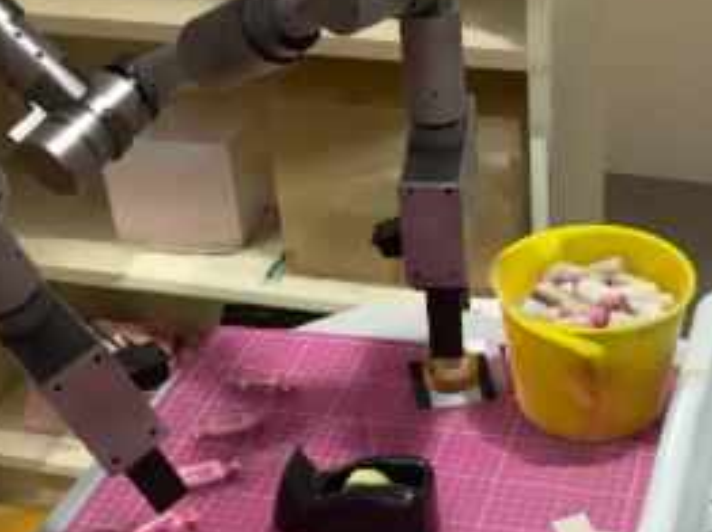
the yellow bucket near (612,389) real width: 13.1 centimeters
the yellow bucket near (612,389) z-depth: 98.9 centimeters
